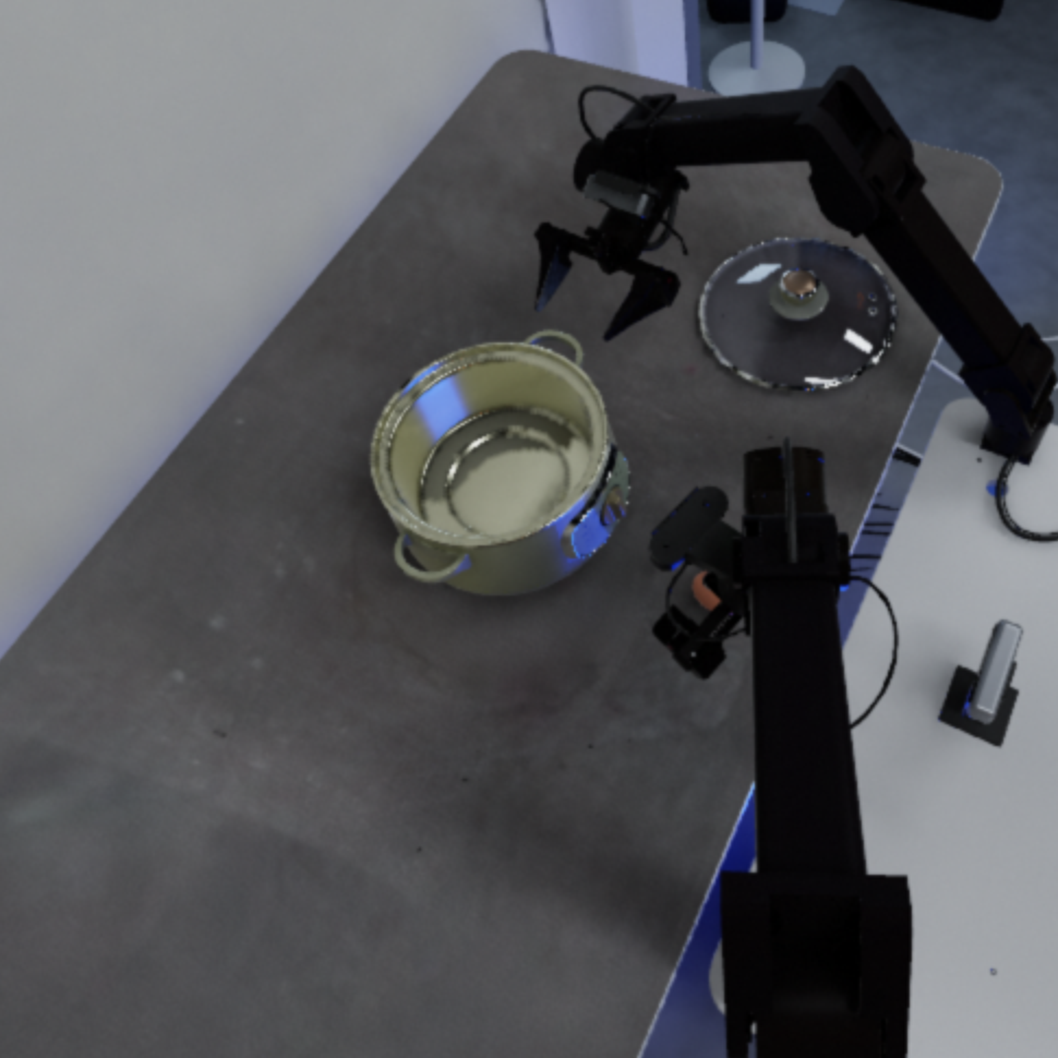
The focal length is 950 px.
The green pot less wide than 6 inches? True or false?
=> false
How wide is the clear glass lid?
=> Looks like 9.4 inches.
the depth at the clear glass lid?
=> It's 44.1 inches away.
